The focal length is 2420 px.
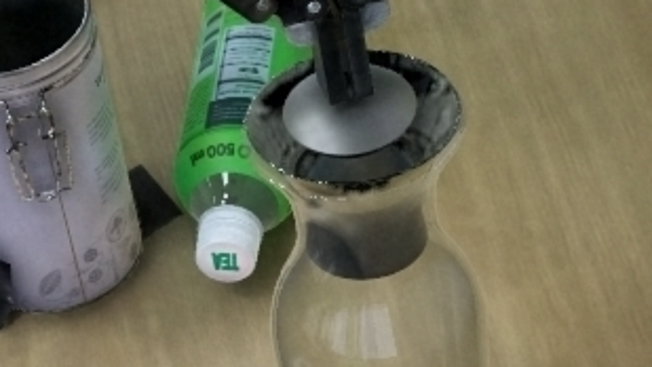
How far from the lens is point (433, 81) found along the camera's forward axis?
0.927 metres

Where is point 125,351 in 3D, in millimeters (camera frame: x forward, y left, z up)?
(1188, 98, -82)

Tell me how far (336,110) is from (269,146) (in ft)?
0.106

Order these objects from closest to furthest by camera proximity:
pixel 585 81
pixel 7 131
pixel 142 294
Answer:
pixel 7 131, pixel 142 294, pixel 585 81

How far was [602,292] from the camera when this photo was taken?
118.2 cm

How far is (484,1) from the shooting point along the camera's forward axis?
53.68 inches

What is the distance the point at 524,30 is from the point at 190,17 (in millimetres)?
192

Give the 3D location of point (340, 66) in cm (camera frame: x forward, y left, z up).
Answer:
(88.8, -0.5, 4.3)

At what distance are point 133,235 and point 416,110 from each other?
32.4 cm

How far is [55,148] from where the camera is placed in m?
1.133

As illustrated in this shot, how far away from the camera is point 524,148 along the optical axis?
126.7cm

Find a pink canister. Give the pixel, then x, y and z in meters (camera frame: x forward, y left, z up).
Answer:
(13, 87), at (1.115, 0.144, 0.044)

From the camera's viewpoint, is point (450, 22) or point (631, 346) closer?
point (631, 346)

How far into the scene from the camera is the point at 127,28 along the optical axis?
1381 mm

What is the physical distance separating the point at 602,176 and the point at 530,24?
0.134 m

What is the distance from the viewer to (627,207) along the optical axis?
48.21 inches

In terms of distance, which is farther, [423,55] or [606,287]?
[423,55]

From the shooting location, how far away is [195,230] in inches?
49.12

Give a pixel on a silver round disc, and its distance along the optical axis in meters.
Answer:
(376, 129), 0.896 meters
